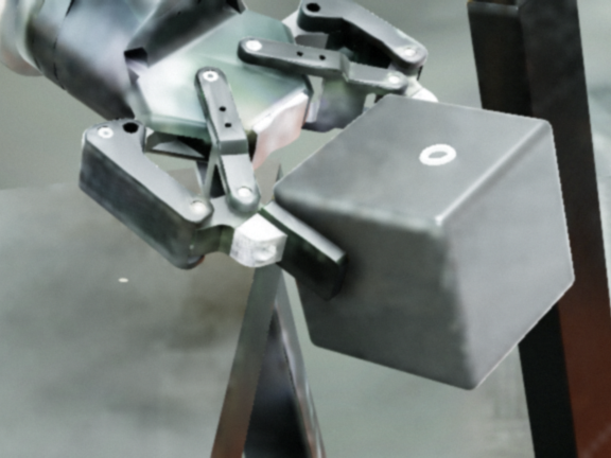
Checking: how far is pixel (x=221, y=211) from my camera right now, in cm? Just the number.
56.1
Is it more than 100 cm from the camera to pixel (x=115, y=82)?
no
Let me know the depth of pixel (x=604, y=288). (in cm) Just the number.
127.0
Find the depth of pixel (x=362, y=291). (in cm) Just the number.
56.1
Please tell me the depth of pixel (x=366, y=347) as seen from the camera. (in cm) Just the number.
57.6
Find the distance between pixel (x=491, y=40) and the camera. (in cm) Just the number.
110.5
